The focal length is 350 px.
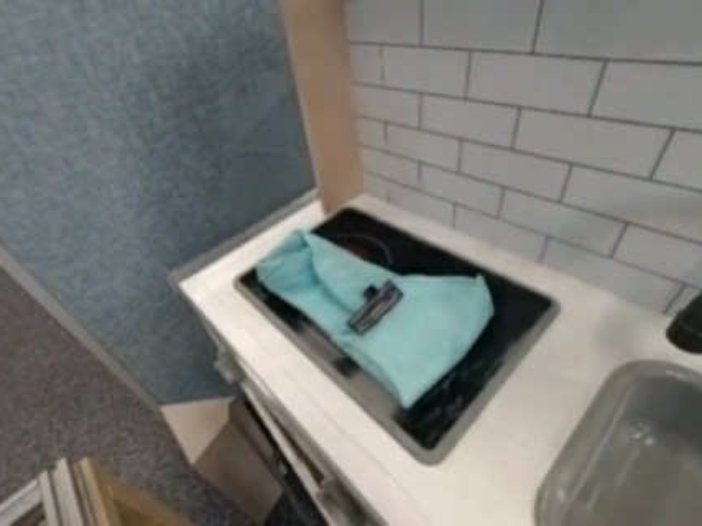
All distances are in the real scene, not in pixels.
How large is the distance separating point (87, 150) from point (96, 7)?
0.155 metres

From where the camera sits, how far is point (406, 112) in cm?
38.2

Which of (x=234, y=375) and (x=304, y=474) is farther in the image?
(x=234, y=375)

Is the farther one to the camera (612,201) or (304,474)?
(304,474)

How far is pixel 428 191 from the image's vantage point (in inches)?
16.66

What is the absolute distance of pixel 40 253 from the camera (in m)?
0.420

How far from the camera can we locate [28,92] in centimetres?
35.4

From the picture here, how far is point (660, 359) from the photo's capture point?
288 mm

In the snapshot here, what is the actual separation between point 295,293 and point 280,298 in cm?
1.7

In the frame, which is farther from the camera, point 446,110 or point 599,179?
point 446,110

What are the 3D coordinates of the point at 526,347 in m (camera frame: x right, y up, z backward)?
(0.141, -0.069, -0.300)

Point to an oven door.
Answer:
[314, 487]

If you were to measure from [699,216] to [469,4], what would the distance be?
22.5 centimetres

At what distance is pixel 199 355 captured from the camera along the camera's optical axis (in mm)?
681

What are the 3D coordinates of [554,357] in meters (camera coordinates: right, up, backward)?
(0.160, -0.075, -0.296)

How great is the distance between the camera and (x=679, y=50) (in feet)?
0.735

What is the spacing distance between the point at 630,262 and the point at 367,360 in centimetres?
23.1

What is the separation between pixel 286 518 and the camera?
0.675 meters

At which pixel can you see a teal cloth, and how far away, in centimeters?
(405, 321), 30.1 centimeters
